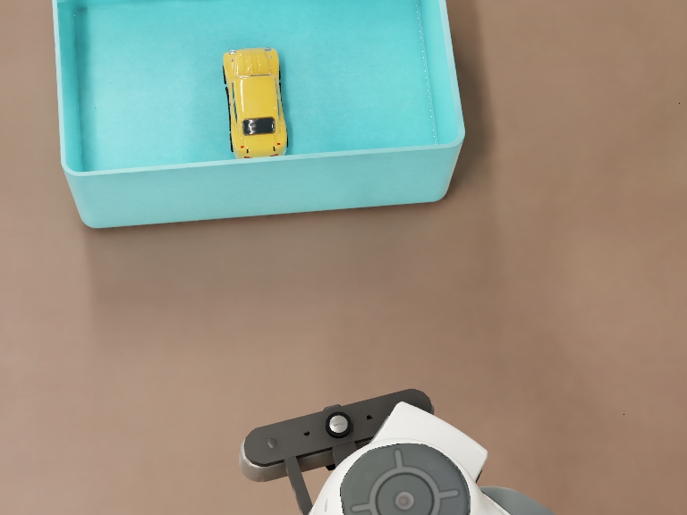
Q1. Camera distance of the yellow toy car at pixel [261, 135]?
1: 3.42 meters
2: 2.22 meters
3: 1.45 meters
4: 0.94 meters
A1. 2

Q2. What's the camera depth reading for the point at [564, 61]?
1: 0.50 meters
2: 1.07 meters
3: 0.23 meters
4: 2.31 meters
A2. 4

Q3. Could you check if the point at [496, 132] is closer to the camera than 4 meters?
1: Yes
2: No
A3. 1

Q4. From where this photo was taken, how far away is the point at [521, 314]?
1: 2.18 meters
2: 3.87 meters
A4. 1

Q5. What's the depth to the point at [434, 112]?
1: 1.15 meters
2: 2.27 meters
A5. 2

